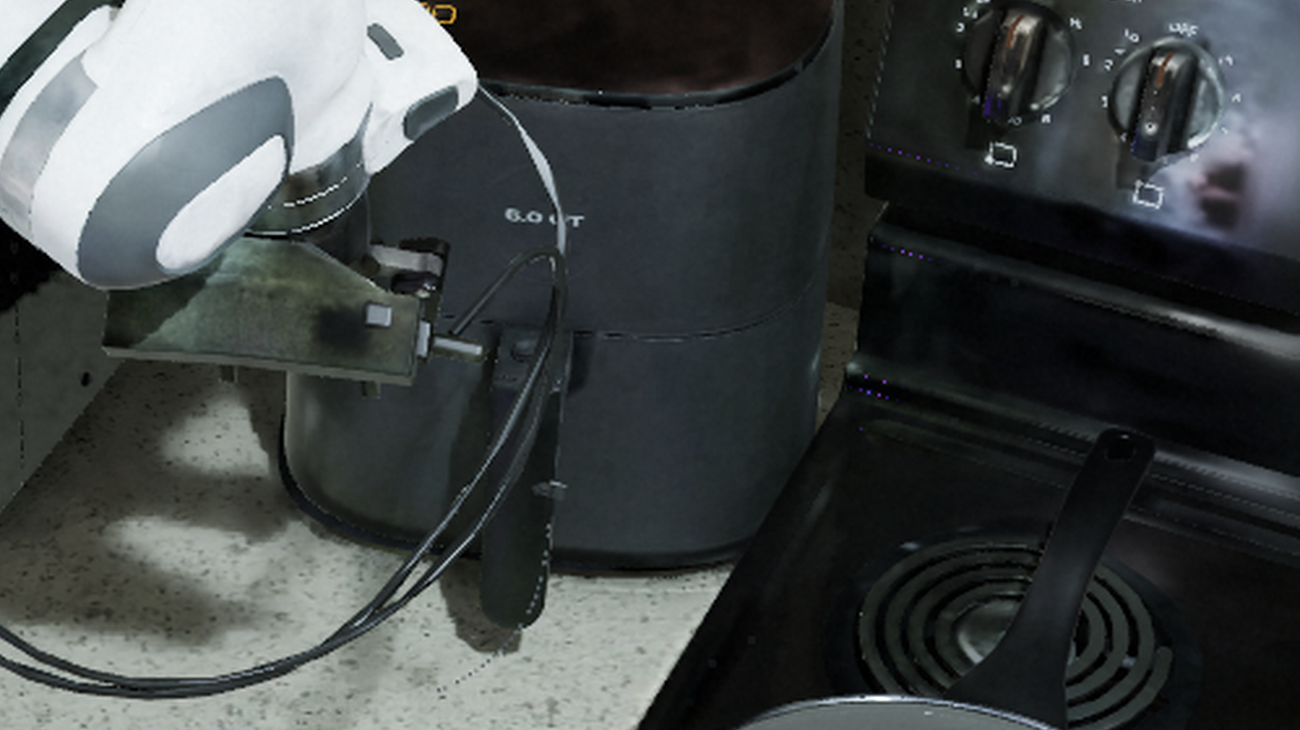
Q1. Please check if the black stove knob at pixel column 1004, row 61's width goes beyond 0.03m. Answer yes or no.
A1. Yes

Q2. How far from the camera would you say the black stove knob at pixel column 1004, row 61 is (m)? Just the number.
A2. 2.22

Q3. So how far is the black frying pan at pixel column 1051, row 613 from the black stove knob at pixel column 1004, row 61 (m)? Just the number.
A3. 0.26

